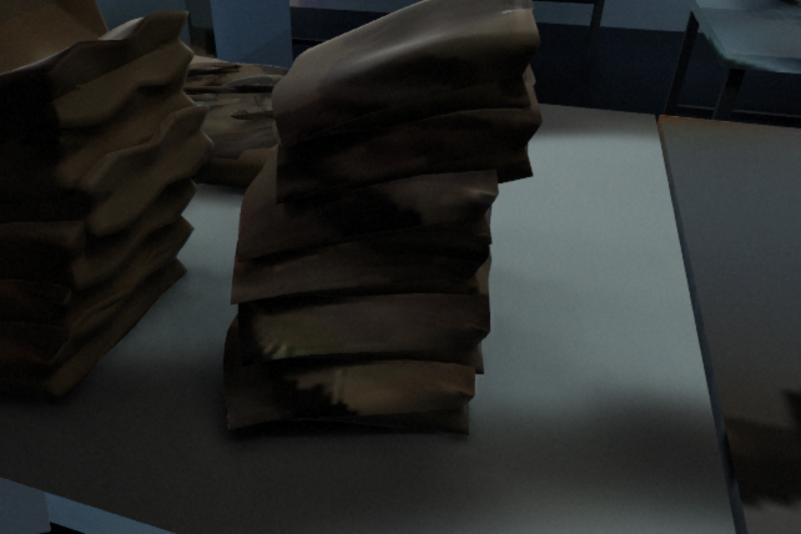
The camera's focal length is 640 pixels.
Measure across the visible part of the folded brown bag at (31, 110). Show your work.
Real size ≈ 6.0 cm
Edge pixels: (15, 68), (41, 133)
Apparent size = √((41 - 15)² + (133 - 68)²) = 70 px
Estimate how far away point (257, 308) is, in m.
0.646
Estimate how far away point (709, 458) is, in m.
0.599
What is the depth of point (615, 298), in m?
0.810
